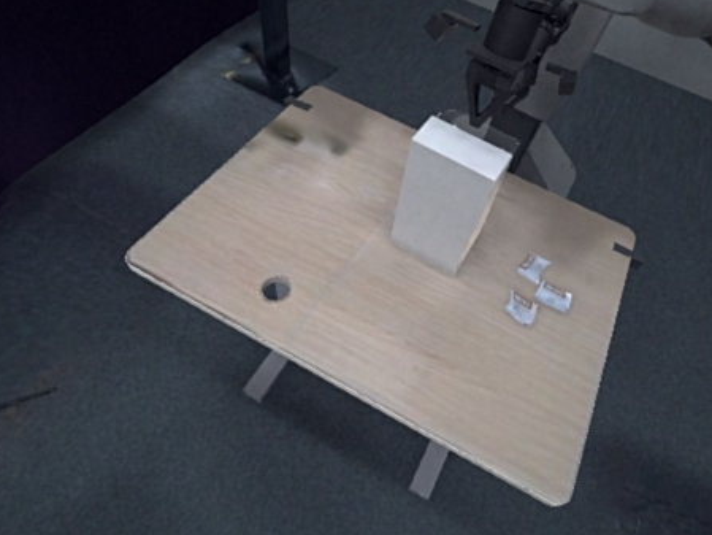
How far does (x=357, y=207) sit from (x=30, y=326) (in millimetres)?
1190

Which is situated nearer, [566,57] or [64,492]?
[566,57]

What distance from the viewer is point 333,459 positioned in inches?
51.71

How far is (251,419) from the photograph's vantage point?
4.471 ft

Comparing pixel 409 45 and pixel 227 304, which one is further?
pixel 409 45

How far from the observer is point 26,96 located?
1.538 metres

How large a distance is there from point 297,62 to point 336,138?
59.99 inches

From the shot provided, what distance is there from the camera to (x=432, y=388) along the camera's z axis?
0.704m

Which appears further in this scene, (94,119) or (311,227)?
(94,119)

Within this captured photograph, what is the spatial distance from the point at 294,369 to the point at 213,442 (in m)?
0.302

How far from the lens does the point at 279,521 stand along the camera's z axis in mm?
1223

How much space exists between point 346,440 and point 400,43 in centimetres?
211.2

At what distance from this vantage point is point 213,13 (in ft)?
6.970

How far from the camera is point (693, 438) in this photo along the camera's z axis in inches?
55.15

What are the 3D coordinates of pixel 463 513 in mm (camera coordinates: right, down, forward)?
(309, 695, 1251)

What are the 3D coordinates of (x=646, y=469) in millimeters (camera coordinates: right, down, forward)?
(913, 632, 1341)

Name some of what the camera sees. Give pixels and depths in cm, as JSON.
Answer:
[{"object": "white organizer", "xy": [435, 224], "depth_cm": 75.0}]

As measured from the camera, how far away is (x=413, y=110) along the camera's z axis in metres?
2.202
